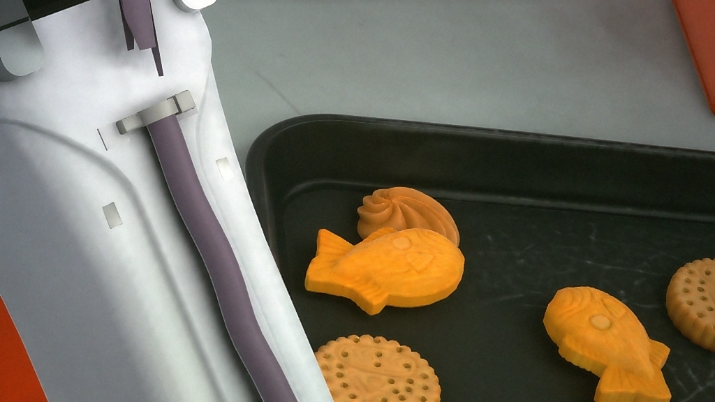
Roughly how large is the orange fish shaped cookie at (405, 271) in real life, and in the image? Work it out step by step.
Real span ≈ 5.9 cm
Endpoints: (307, 271), (463, 271)
Span in the image = 463 - 307 = 156 px
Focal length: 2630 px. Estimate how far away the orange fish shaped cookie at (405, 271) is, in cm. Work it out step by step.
Depth = focal length × real span / span in the image = 2630 × 5.9 / 156 = 99.5 cm
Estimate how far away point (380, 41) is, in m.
1.122
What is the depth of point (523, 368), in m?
0.969
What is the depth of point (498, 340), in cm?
97.9
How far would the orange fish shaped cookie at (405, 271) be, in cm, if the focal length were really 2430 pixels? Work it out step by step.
Depth = focal length × real span / span in the image = 2430 × 5.9 / 156 = 91.9 cm
